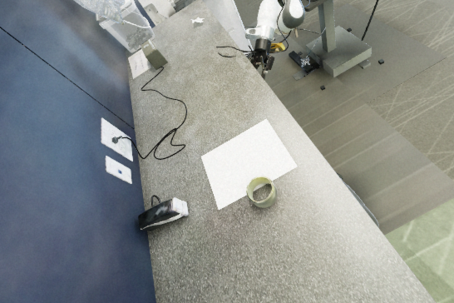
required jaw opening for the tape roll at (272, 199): 3.7in.
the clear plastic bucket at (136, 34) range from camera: 57.3in.
